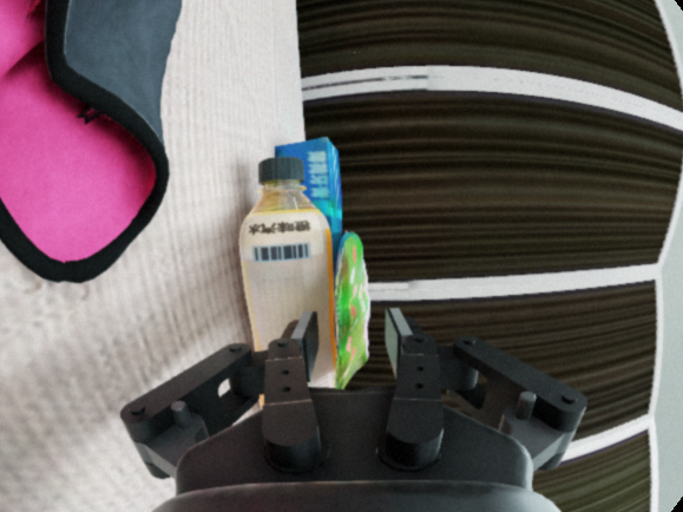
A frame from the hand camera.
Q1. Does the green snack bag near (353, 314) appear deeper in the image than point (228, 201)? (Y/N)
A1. N

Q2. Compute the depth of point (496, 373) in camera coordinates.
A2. Somewhere near 8.0 centimeters.

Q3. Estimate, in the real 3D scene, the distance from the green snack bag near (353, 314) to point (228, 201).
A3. ~10.8 centimeters

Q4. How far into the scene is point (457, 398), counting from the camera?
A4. It's 9.9 centimeters away.

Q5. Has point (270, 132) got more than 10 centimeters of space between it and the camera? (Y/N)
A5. Y

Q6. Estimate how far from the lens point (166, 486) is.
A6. It's about 9.6 centimeters away.

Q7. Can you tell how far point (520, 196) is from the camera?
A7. Somewhere near 56.1 centimeters.

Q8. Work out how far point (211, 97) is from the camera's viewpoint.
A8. Its depth is about 15.3 centimeters.

